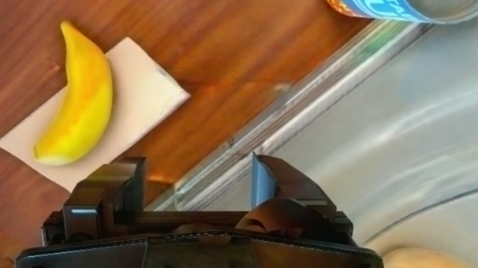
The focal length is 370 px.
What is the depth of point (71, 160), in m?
0.238
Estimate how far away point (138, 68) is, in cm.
24.0
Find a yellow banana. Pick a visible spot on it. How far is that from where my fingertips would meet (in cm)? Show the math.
Where the fingertips would meet: pixel (198, 180), depth ≈ 16.3 cm
Yellow banana: pixel (84, 91), depth ≈ 21.4 cm
Ahead = object depth - fingertip depth = 21.4 - 16.3 = 5.1 cm
Right of the fingertips ≈ -6.5 cm
Down from the fingertips ≈ -4.7 cm
Total distance = √(ahead² + right² + down²) = √(5.1² + (-6.5)² + (-4.7)²) = 9.5 cm
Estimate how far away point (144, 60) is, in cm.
23.9
